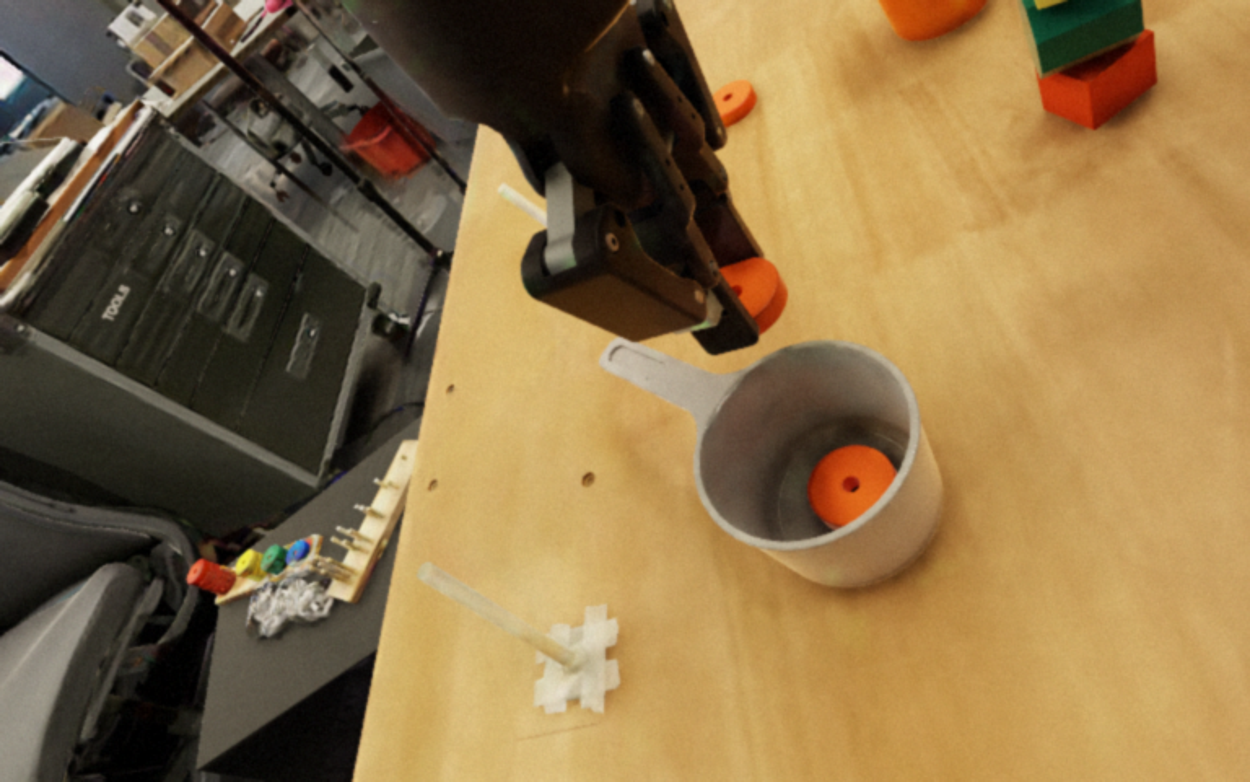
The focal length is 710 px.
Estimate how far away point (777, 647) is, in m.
0.286
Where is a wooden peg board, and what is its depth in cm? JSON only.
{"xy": [363, 556], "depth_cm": 87.9}
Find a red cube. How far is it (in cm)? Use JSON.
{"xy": [1117, 77], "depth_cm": 31.4}
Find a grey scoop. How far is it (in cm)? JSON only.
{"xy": [733, 468], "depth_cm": 30.1}
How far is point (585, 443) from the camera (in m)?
0.413
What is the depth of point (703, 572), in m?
0.324
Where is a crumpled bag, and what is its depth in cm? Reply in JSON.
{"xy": [269, 600], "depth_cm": 90.3}
